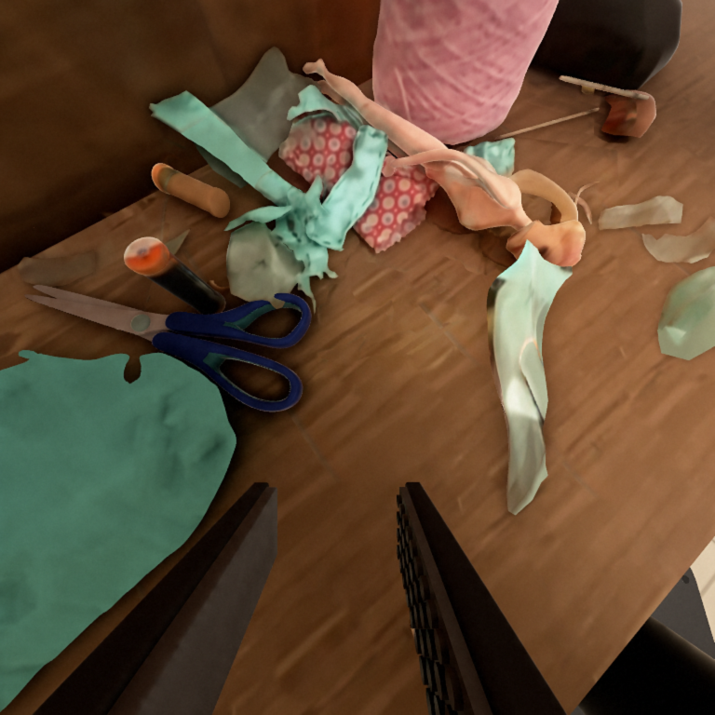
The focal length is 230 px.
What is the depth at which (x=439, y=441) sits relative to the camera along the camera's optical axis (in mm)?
151

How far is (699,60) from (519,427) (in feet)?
1.511

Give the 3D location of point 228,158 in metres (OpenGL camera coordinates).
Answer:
(-0.098, 0.150, -0.173)

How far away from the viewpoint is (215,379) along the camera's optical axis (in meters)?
0.150

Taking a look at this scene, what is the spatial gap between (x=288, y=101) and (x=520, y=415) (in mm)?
312

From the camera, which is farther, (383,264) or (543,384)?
(383,264)

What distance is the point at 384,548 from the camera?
5.38 inches

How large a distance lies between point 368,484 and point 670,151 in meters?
0.399

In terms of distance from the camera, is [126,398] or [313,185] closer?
[126,398]

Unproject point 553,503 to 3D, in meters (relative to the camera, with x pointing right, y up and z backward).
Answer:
(0.122, -0.091, -0.142)

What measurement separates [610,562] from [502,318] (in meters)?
0.157

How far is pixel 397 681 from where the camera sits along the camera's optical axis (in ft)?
0.400

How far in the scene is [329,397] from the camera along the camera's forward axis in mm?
159

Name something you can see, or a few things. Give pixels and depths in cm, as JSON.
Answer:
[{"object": "pale scrap", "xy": [259, 261], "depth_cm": 16.3}, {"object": "long pale green strip", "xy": [531, 283], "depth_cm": 13.2}, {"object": "black thread spool", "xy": [195, 289], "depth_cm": 14.5}, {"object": "tan thread spool", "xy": [191, 189], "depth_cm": 18.0}]

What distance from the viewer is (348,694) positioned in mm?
121

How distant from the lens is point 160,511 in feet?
0.423

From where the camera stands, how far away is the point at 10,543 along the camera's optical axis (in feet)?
0.389

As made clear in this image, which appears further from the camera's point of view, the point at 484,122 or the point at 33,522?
the point at 484,122
